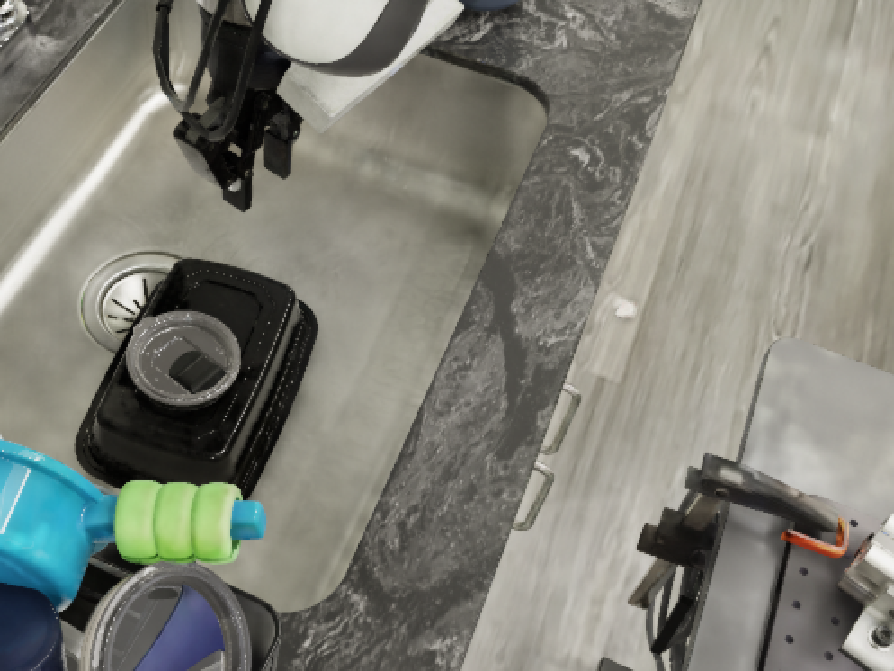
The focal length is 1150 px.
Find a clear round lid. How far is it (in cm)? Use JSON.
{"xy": [198, 376], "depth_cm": 88.9}
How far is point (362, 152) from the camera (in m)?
1.112
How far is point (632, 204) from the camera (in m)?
2.103
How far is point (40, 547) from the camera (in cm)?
50.1
